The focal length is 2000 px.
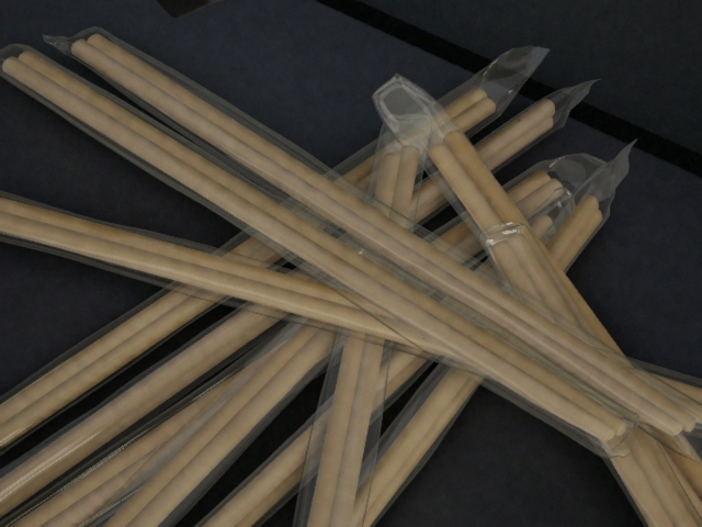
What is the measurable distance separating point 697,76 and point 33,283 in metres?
0.19

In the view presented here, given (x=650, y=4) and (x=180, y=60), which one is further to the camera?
(x=180, y=60)

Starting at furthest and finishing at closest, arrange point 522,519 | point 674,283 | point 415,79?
point 415,79 → point 674,283 → point 522,519

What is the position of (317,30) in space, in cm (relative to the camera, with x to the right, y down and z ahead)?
(-1.0, -7.1, 60.5)

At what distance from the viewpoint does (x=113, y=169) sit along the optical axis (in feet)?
1.87

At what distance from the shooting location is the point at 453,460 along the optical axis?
0.50 m

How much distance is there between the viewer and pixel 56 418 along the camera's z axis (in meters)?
0.51

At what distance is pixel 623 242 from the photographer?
55.0 centimetres

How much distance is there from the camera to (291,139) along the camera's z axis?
1.891 ft

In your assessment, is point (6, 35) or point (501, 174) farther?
point (6, 35)

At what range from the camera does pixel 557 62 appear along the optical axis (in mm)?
584

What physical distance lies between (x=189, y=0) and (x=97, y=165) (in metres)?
0.10

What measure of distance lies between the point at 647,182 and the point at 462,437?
10.3 cm

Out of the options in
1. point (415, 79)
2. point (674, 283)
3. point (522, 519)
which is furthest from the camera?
point (415, 79)

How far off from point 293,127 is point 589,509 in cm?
15.2

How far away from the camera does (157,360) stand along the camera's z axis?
52.6cm

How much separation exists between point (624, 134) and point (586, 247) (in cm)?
5.1

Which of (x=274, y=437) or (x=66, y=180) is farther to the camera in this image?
(x=66, y=180)

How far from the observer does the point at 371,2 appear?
61.6 centimetres

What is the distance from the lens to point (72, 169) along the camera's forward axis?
0.57m

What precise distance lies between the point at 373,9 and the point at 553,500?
0.19 m

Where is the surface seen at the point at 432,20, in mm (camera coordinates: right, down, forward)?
(25, -73, 605)

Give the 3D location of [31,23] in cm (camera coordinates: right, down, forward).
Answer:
(-9.7, -7.3, 60.9)
